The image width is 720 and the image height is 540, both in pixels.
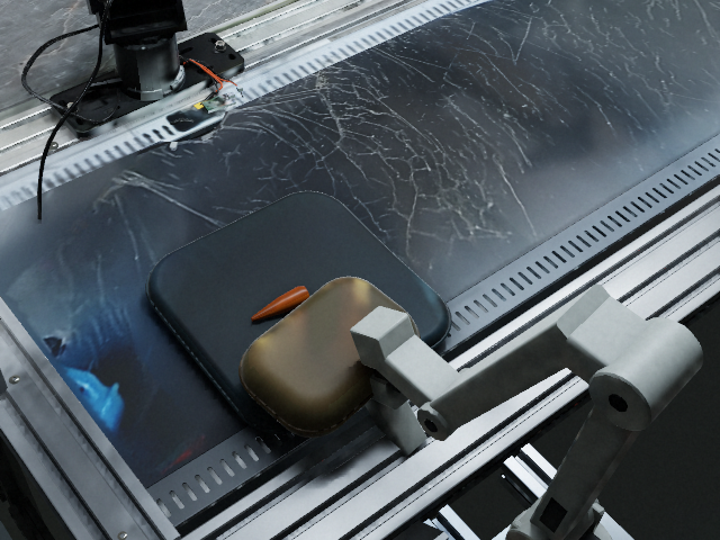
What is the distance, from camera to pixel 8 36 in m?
1.08

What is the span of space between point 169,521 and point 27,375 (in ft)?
0.59

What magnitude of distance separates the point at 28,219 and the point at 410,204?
14.03 inches

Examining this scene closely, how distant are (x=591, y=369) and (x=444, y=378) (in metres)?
0.18

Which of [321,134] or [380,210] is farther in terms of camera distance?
[321,134]

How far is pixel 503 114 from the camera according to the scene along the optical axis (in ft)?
3.37

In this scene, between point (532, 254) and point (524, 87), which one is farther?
point (524, 87)

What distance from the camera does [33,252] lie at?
0.87 meters

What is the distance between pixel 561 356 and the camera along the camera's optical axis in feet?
1.73

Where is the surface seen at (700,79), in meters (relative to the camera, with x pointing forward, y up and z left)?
(1.084, 0.213, -0.381)

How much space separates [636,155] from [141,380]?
0.55m

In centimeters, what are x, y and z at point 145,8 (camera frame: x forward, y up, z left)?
(95.3, 25.7, 21.1)

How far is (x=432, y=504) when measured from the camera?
2.386 ft

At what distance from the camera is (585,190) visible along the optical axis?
956 millimetres

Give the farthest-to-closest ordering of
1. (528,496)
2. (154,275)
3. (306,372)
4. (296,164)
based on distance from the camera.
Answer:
(296,164) > (154,275) > (528,496) > (306,372)

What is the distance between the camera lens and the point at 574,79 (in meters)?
1.07

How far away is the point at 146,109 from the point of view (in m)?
1.00
